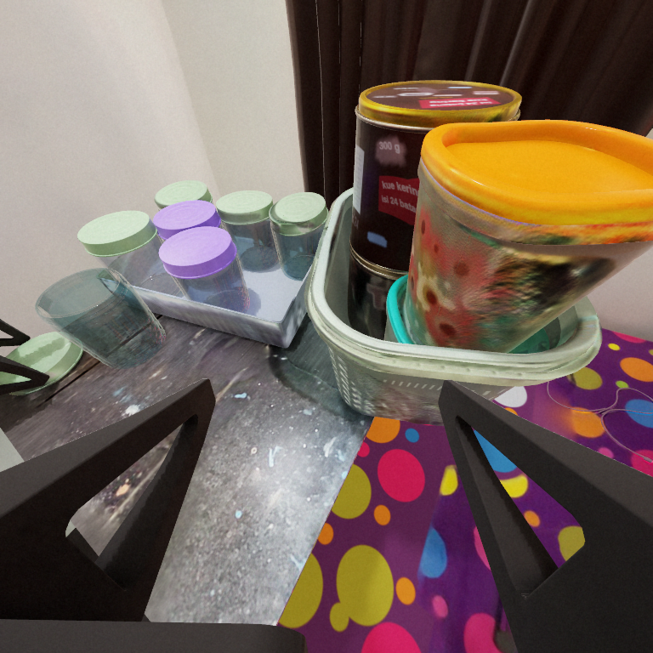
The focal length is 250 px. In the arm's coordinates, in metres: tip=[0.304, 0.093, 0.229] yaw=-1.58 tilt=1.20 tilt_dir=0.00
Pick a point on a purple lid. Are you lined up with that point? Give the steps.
Purple lid: pixel (188, 255)
Going straight down, the gripper lands at: (330, 475)
Error right in the picture: about -0.181 m
Error up in the picture: about 0.224 m
Picture right, in the arm's axes = (cos(yaw), sin(yaw)) = (cos(-1.58), sin(-1.58)) = (-0.009, -1.000)
Picture up, in the arm's axes = (-sin(yaw), cos(yaw)) = (1.000, -0.009)
Move = error right * picture right + error up * picture up = -0.181 * (-0.009, -1.000) + 0.224 * (1.000, -0.009) = (0.226, 0.179) m
New position = tip + move = (0.304, 0.093) + (0.226, 0.179) = (0.530, 0.272) m
Length of the move = sqrt(0.226^2 + 0.179^2) = 0.288 m
Lined up (within 0.02 m)? 0.288 >= 0.02, so no
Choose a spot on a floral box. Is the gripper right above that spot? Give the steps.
Floral box: pixel (473, 252)
Going straight down, the gripper lands at: (330, 475)
Error right in the picture: about 0.072 m
Error up in the picture: about 0.061 m
Picture right, in the arm's axes = (cos(yaw), sin(yaw)) = (cos(-1.58), sin(-1.58)) = (-0.009, -1.000)
Picture up, in the arm's axes = (-sin(yaw), cos(yaw)) = (1.000, -0.009)
Move = error right * picture right + error up * picture up = 0.072 * (-0.009, -1.000) + 0.061 * (1.000, -0.009) = (0.060, -0.073) m
New position = tip + move = (0.304, 0.093) + (0.060, -0.073) = (0.364, 0.020) m
Length of the move = sqrt(0.060^2 + (-0.073)^2) = 0.094 m
Lined up (within 0.02 m)? 0.094 >= 0.02, so no
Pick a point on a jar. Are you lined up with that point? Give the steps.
Jar: pixel (100, 321)
Going straight down, the gripper lands at: (330, 475)
Error right in the picture: about -0.266 m
Error up in the picture: about 0.139 m
Picture right, in the arm's axes = (cos(yaw), sin(yaw)) = (cos(-1.58), sin(-1.58)) = (-0.009, -1.000)
Picture up, in the arm's axes = (-sin(yaw), cos(yaw)) = (1.000, -0.009)
Move = error right * picture right + error up * picture up = -0.266 * (-0.009, -1.000) + 0.139 * (1.000, -0.009) = (0.141, 0.265) m
New position = tip + move = (0.304, 0.093) + (0.141, 0.265) = (0.445, 0.358) m
Length of the move = sqrt(0.141^2 + 0.265^2) = 0.300 m
Lined up (within 0.02 m)? 0.300 >= 0.02, so no
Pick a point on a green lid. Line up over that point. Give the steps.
Green lid: pixel (96, 241)
Going straight down, the gripper lands at: (330, 475)
Error right in the picture: about -0.313 m
Error up in the picture: about 0.252 m
Picture right, in the arm's axes = (cos(yaw), sin(yaw)) = (cos(-1.58), sin(-1.58)) = (-0.009, -1.000)
Picture up, in the arm's axes = (-sin(yaw), cos(yaw)) = (1.000, -0.009)
Move = error right * picture right + error up * picture up = -0.313 * (-0.009, -1.000) + 0.252 * (1.000, -0.009) = (0.255, 0.311) m
New position = tip + move = (0.304, 0.093) + (0.255, 0.311) = (0.559, 0.404) m
Length of the move = sqrt(0.255^2 + 0.311^2) = 0.402 m
Lined up already (within 0.02 m)? 0.402 >= 0.02, so no
